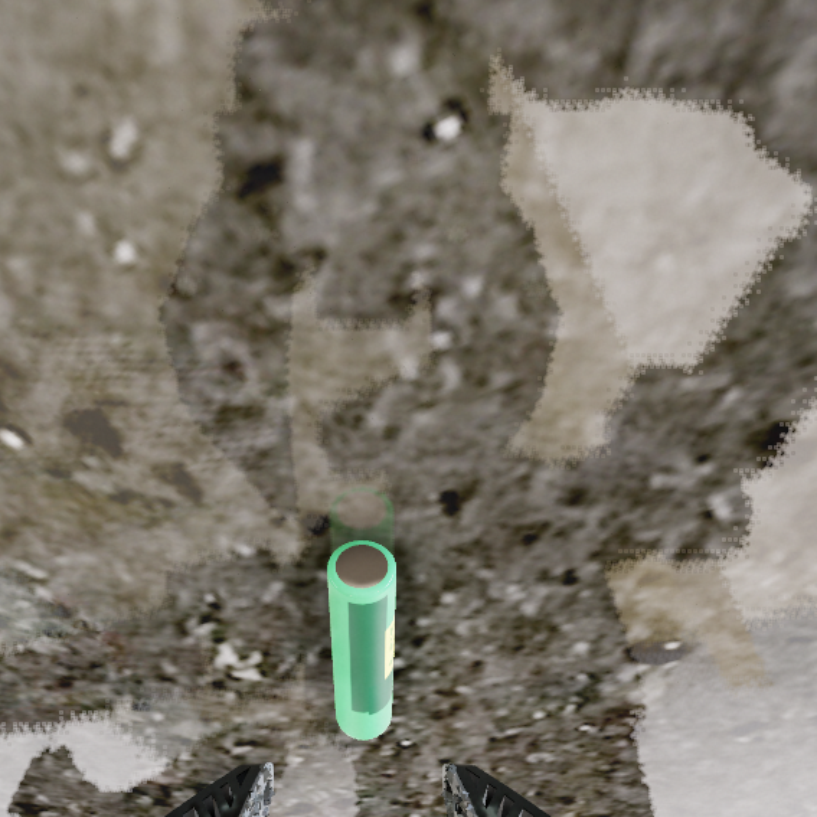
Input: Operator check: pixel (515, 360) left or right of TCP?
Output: Hmm, right.
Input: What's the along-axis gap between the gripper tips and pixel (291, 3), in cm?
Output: 0.8cm in the pointing direction.
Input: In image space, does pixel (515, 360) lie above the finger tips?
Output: Yes.
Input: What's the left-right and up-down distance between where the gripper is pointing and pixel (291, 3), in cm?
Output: Shift it 0.6cm to the left and 9.8cm up.
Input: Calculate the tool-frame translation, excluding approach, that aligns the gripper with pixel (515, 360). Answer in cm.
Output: Move 2.0cm to the right and 5.6cm up.
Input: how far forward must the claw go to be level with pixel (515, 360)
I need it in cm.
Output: 1.3cm along the approach axis.
